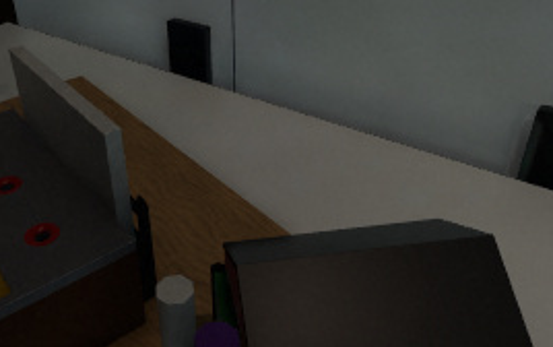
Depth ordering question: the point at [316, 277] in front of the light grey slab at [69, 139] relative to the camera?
yes

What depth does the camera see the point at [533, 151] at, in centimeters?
50 cm

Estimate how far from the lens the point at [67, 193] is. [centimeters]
34 cm

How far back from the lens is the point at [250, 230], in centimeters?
42 cm

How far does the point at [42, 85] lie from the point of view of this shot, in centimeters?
34 cm

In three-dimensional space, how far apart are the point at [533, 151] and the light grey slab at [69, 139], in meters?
0.37 m

